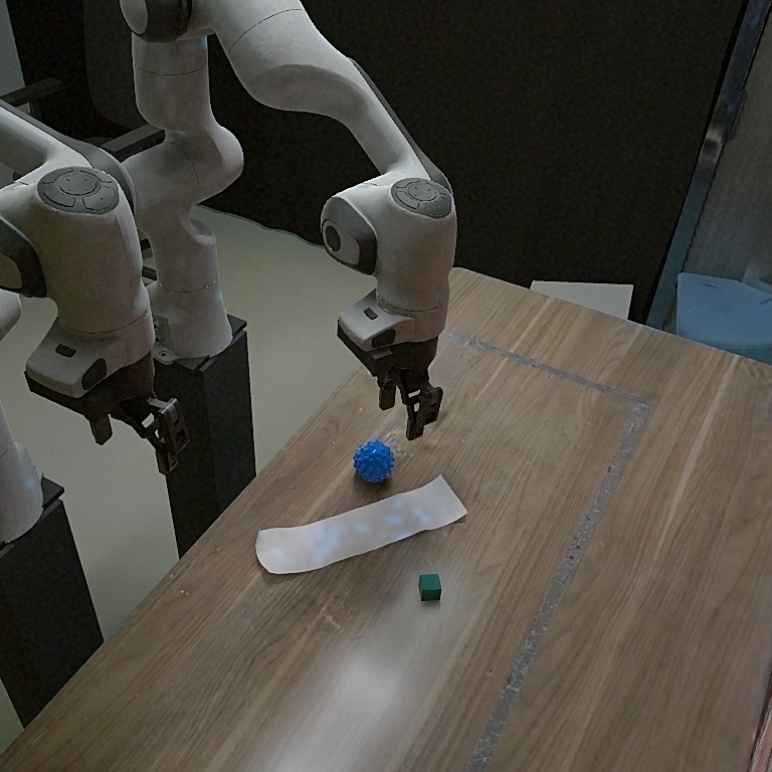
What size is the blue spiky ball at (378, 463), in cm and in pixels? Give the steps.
Actual size ≈ 6.3 cm
Edges: (356, 450), (391, 472)
Size in the image = √((391 − 356)² + (472 − 450)²) = 41 px
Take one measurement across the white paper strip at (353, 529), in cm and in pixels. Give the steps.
Actual size ≈ 31.5 cm
Edges: (258, 559), (457, 497)
Size in the image = √((457 − 258)² + (559 − 497)²) = 208 px
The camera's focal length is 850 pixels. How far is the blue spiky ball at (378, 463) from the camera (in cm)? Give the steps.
Depth = focal length × actual size ÷ size in the image = 850 × 6.3 ÷ 41 = 130.6 cm
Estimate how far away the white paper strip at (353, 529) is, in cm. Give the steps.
Depth = focal length × actual size ÷ size in the image = 850 × 31.5 ÷ 208 = 128.7 cm
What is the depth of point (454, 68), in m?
2.72
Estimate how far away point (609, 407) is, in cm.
143.5
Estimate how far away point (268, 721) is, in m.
1.03
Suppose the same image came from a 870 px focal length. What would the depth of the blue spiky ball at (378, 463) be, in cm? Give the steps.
Depth = focal length × actual size ÷ size in the image = 870 × 6.3 ÷ 41 = 133.7 cm
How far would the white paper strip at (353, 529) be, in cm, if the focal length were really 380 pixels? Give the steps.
Depth = focal length × actual size ÷ size in the image = 380 × 31.5 ÷ 208 = 57.5 cm
